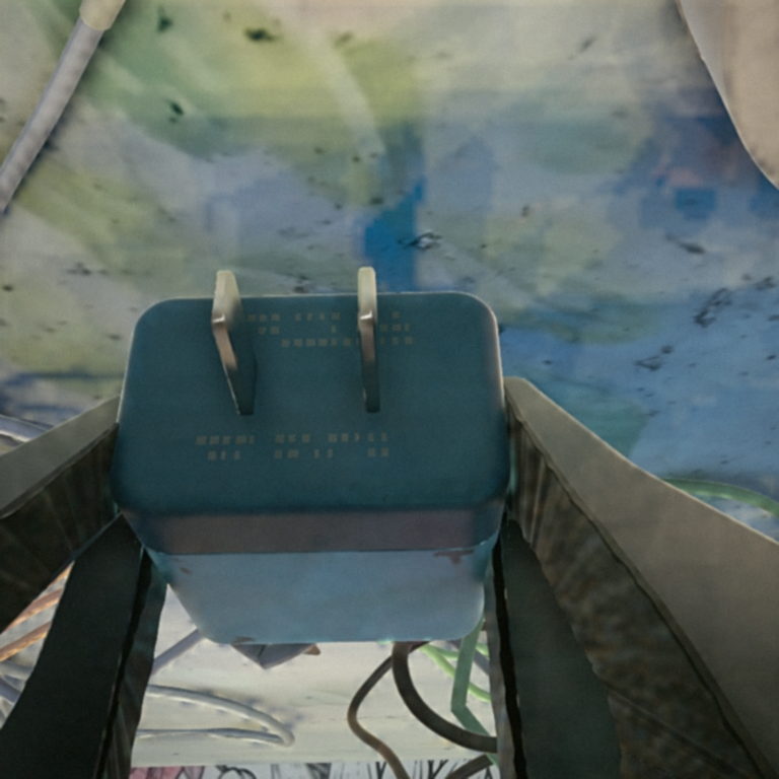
In the photo, the black charging cable seen at x=441, y=726 is found to the right of the gripper.
Measured along the approach axis, the fingertips are short of the black charging cable seen at x=441, y=726 by 15 millimeters.
